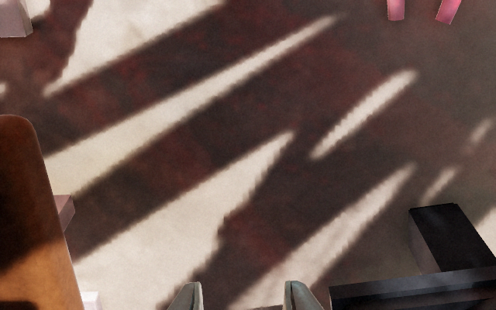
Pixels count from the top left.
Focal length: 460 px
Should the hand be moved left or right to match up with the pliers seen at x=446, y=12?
right

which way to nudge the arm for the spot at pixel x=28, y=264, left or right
left

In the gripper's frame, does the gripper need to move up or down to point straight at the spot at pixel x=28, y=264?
down

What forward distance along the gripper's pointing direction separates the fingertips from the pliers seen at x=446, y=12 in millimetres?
250 millimetres

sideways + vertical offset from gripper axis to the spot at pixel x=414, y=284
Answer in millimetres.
right by 116 millimetres and down by 142 millimetres

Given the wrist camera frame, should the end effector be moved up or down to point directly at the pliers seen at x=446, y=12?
up

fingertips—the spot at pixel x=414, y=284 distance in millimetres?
240 millimetres

